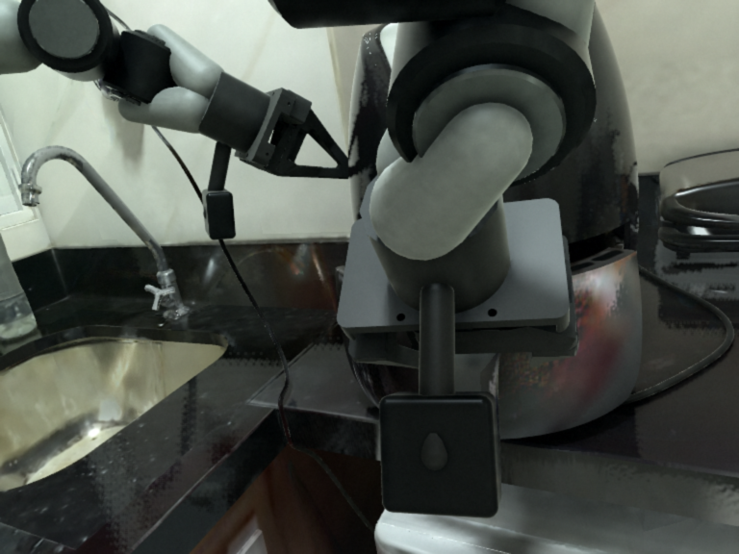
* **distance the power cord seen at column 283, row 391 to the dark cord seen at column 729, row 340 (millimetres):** 401
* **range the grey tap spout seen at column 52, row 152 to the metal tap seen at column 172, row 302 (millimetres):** 264
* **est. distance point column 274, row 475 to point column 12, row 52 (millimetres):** 409
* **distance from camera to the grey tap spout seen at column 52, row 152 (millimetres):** 661
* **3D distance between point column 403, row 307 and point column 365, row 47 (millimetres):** 288
